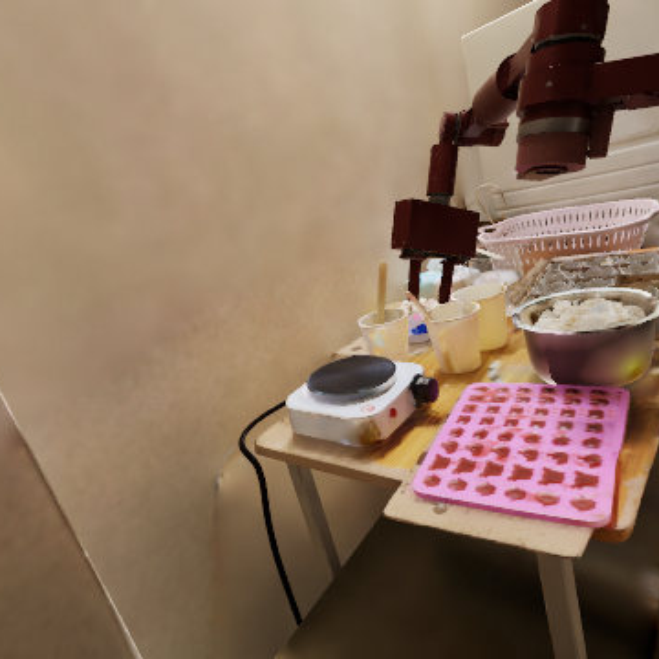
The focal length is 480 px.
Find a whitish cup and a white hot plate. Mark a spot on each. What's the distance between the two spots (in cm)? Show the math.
Whitish cup: at (456, 328), depth ~ 67.4 cm
White hot plate: at (350, 399), depth ~ 60.3 cm
Gap in the image plane ~ 18.4 cm
Depth gap = 67.4 - 60.3 = 7.1 cm
Distance = sqrt(gap in the image plane**2 + depth gap**2) = sqrt(18.4**2 + 7.1**2) = 19.7 cm
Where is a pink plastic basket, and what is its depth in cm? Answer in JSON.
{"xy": [632, 224], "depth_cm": 83.9}
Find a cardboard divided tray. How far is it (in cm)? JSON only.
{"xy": [648, 279], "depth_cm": 72.6}
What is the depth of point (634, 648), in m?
0.567
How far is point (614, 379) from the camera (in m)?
0.541
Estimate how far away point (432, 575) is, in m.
0.709
